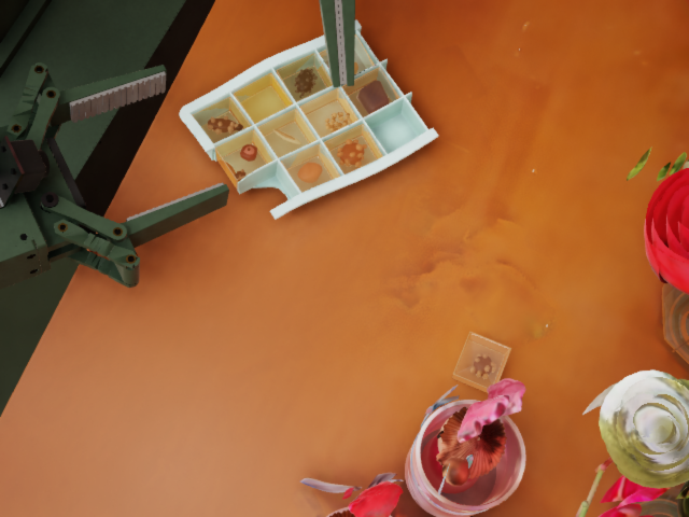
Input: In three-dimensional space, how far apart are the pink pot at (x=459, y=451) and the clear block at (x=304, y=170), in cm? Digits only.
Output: 24.1
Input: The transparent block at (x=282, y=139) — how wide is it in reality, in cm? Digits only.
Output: 3.1
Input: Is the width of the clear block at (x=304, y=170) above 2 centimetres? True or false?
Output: true
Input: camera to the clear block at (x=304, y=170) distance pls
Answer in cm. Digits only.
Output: 72.3
